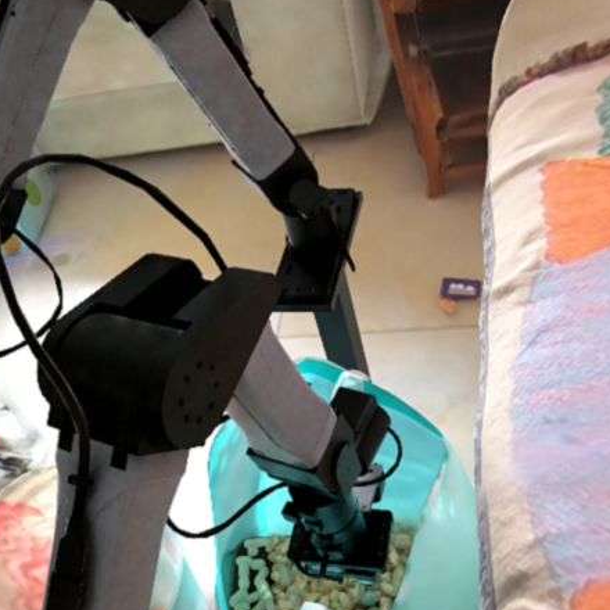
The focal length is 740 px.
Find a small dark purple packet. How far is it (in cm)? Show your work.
Pixel: (448, 287)
Opposite edges: (438, 293), (479, 297)
Apparent span = √((479 − 438)² + (297 − 293)²) = 41 px
True span ≈ 7.0 cm
Depth = focal length × true span ÷ apparent span = 740 × 7.0 ÷ 41 = 126.3 cm
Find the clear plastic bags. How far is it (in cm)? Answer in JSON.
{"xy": [7, 452], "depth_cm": 109.4}
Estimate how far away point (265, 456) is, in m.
0.612
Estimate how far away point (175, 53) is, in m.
0.667
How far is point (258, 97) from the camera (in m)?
0.744
